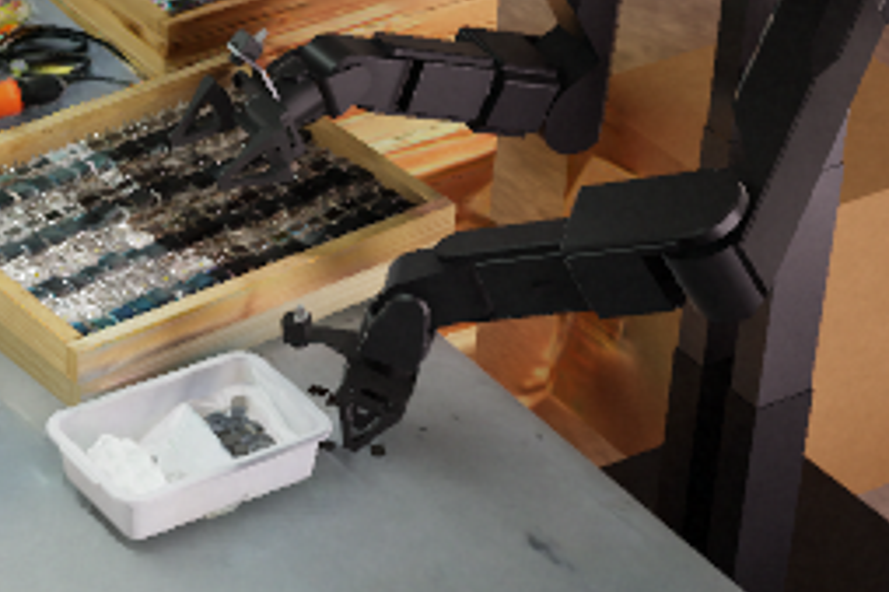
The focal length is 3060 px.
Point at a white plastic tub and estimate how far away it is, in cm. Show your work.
Position in the image: (302, 415)
Opposite edges: (77, 483), (311, 400)
Size in the image = √((311 − 77)² + (483 − 400)²) = 248 px
Physical size ≈ 24.1 cm
Distance = focal length × physical size ÷ size in the image = 3060 × 24.1 ÷ 248 = 297.4 cm
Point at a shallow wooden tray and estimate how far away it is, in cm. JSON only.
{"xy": [68, 348], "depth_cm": 299.5}
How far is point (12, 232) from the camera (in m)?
3.19
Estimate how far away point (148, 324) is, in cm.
302.0
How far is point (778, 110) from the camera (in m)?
2.70
